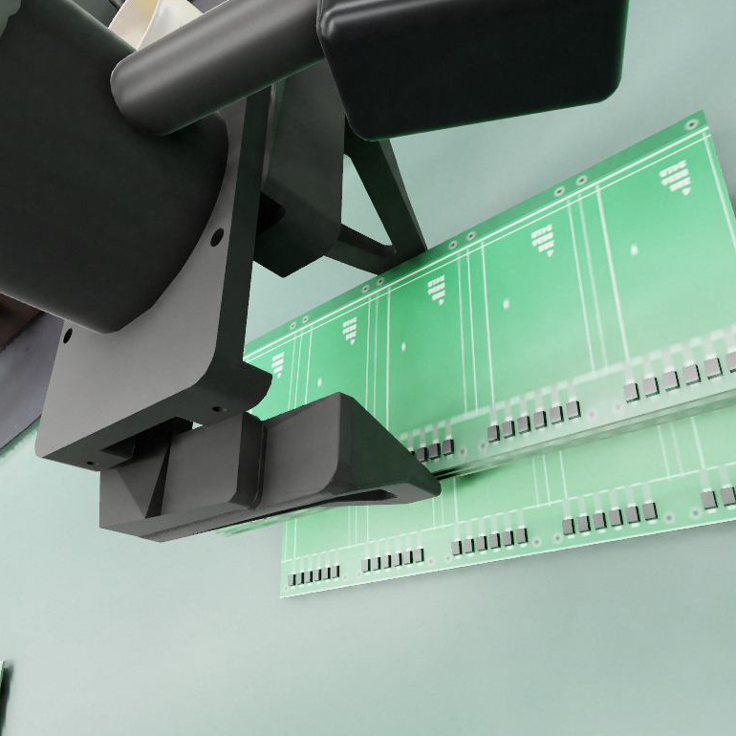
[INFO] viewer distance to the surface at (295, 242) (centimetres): 14.8
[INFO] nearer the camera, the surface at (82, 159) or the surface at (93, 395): surface at (82, 159)
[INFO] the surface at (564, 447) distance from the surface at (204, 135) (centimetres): 11.3
